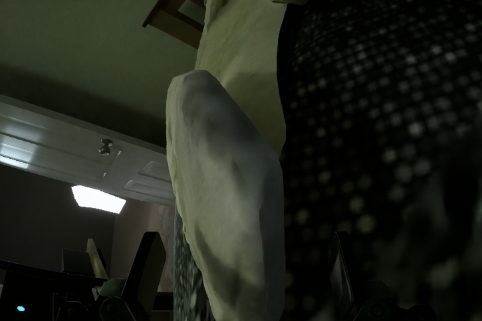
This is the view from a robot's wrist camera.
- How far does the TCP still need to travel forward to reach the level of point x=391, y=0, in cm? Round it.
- 20 centimetres
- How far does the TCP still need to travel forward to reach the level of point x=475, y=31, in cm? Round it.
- 10 centimetres
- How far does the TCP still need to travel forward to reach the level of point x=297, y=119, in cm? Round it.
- 15 centimetres
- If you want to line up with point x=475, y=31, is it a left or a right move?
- Right
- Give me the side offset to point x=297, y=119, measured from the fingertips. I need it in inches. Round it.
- Right by 2 inches
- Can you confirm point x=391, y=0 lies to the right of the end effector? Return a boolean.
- True
